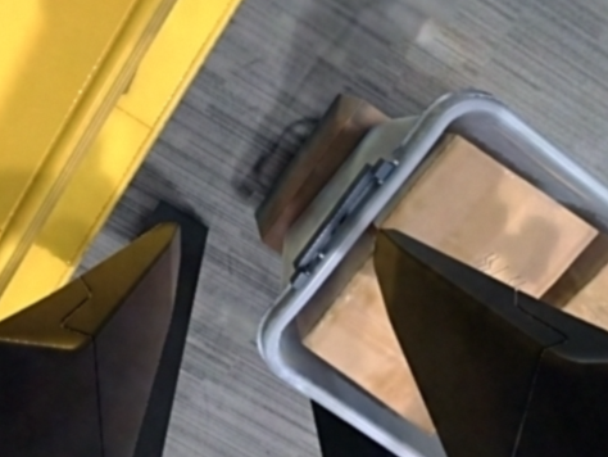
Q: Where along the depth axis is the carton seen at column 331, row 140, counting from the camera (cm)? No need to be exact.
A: 89
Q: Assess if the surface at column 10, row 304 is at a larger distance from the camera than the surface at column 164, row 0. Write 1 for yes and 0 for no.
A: 1
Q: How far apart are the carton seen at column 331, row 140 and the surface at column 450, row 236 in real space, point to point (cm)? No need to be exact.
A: 37
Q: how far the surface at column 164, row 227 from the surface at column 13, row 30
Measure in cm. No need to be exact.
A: 24
